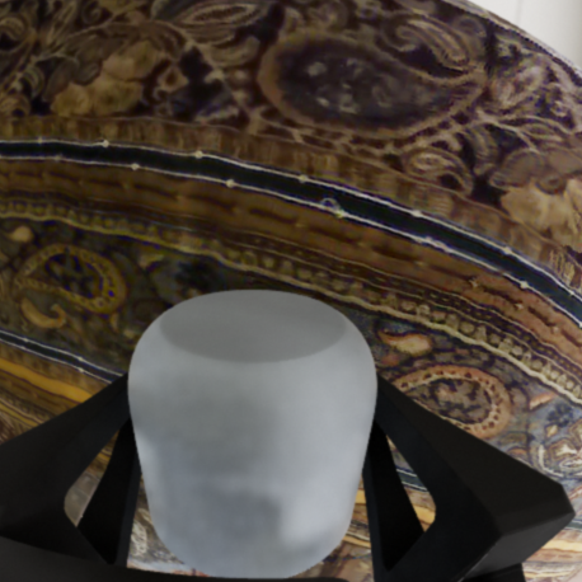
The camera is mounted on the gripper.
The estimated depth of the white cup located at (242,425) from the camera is 7 centimeters.
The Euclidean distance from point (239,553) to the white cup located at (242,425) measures 4 centimeters.
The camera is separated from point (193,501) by 7 centimeters.
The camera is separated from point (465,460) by 6 centimeters.
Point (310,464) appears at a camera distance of 7 centimeters.
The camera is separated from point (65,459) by 6 centimeters.
